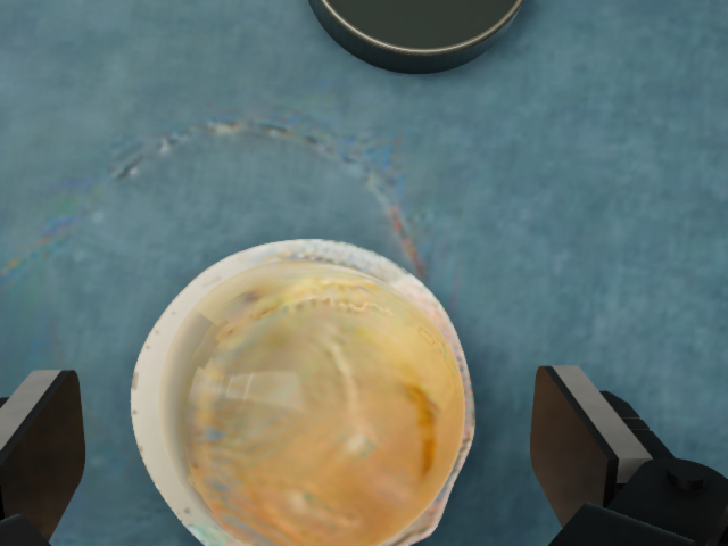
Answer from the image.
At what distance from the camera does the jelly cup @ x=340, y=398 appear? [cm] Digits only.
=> 16.5
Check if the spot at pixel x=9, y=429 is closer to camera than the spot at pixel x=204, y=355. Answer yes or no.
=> Yes
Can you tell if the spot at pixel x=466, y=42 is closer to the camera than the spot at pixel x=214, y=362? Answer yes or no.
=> No
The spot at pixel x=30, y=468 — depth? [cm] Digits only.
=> 11.9
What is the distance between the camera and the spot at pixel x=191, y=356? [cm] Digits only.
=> 16.9
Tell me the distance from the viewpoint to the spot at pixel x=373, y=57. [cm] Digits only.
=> 22.3
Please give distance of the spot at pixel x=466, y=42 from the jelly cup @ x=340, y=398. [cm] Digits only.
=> 10.8
